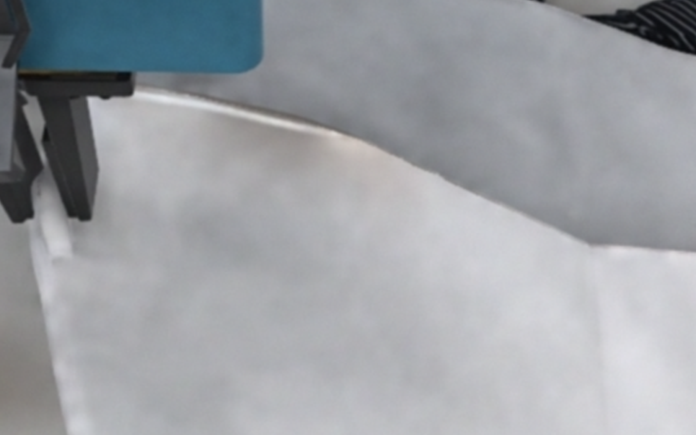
Camera-to-surface at (196, 116) range? Answer in a sentence.
Seen from the camera, the surface at (196, 116) lies at a depth of 36.2 centimeters.

In this picture, how far from the camera is the surface at (175, 139)? Answer in a sentence.
Along the camera's viewing axis, the surface at (175, 139) is 35.3 centimeters out.

Distance of the surface at (620, 106) from the lens? Answer in a sentence.
From the lens, the surface at (620, 106) is about 52.2 centimeters away.

The surface at (181, 427) — depth? Answer in a sentence.
Seen from the camera, the surface at (181, 427) lies at a depth of 28.5 centimeters.

Determine whether the surface at (439, 74) is positioned at a distance of less than 100 centimeters from the camera.
Yep

What's the camera's distance to the surface at (290, 399)? Answer in a sentence.
The surface at (290, 399) appears at a camera distance of 29.6 centimeters.

How far away from the viewer does the surface at (649, 57) sit? Answer in a sentence.
From the viewpoint of this photo, the surface at (649, 57) is 56.5 centimeters away.

Give an estimate of the distance between the surface at (175, 139) and the surface at (620, 106). Answer in a sentence.
The distance from the surface at (175, 139) to the surface at (620, 106) is 30.8 centimeters.

